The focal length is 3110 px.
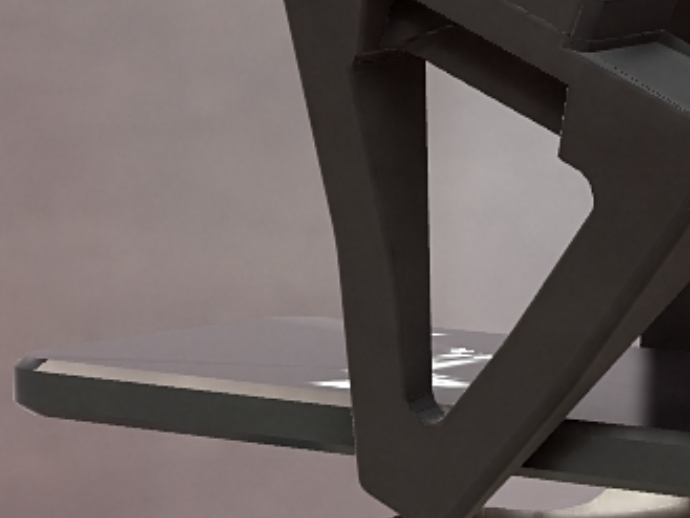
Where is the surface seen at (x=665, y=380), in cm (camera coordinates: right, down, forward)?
(4.3, 1.6, 41.9)

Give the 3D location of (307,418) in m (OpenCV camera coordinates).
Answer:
(-0.005, 0.021, 0.404)

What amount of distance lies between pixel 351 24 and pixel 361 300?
0.128 feet

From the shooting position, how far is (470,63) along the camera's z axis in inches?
14.36

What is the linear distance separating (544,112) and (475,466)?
0.160 feet

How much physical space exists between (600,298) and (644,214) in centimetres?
1.5

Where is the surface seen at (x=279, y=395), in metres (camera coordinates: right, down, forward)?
(-0.008, 0.018, 0.407)

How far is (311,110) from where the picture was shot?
0.377m

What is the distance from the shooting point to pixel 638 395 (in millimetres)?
404

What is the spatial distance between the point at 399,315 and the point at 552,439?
0.079 feet

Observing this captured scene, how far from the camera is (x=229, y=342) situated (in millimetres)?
453

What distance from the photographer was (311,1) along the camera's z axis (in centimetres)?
36.8

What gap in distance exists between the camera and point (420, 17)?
14.39 inches

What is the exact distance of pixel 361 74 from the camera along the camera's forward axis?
37.1cm

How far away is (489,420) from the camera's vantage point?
0.378m

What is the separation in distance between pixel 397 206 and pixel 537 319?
0.082 feet

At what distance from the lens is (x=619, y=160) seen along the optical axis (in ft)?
1.134
